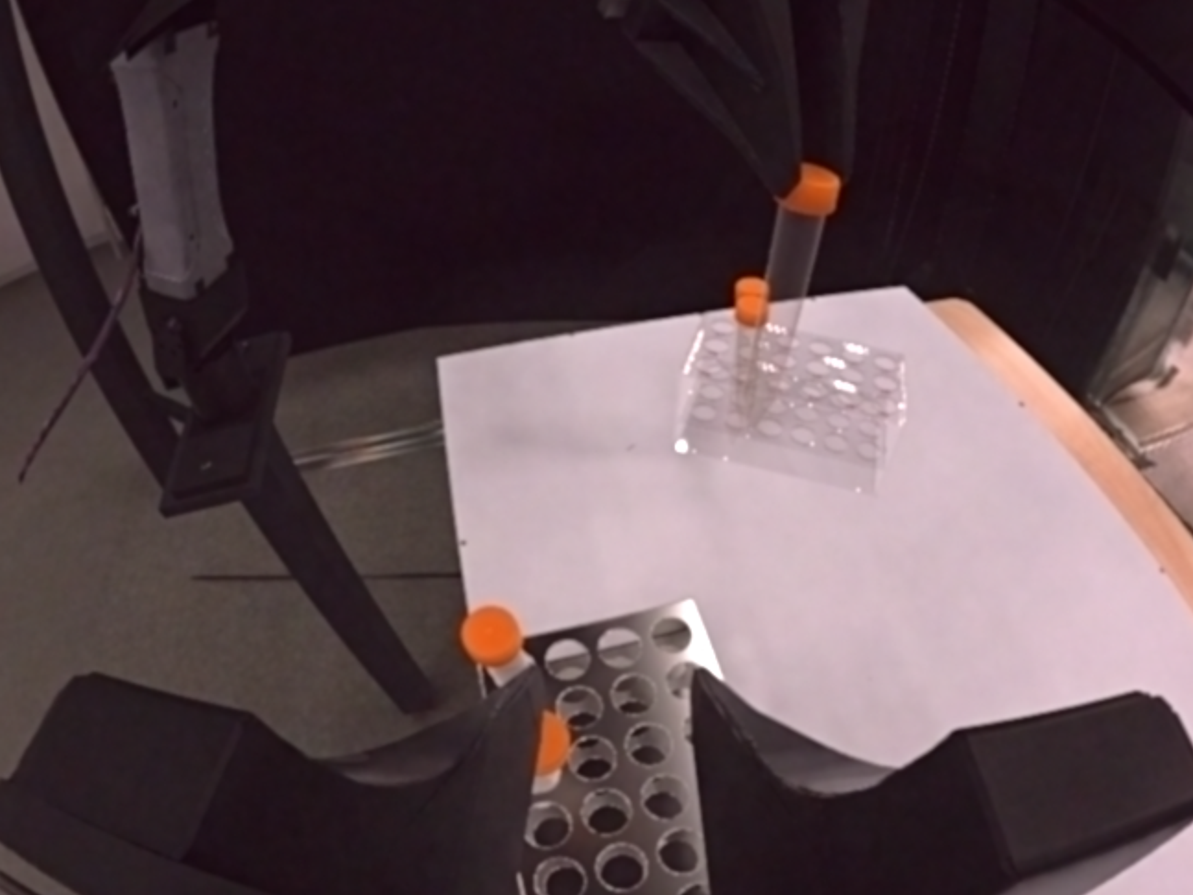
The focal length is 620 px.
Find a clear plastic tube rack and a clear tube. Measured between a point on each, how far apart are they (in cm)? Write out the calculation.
Clear plastic tube rack: pixel (784, 432), depth ≈ 41.7 cm
Clear tube: pixel (797, 237), depth ≈ 19.4 cm
Offset across the image ≈ 8.2 cm
Depth offset = 41.7 − 19.4 = 22.3 cm
Total distance = √(offset across the image² + depth offset²) = √(8.2² + 22.3²) = 23.8 cm
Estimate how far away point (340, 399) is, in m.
1.554
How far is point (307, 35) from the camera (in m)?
0.850
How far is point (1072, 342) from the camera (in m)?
1.371
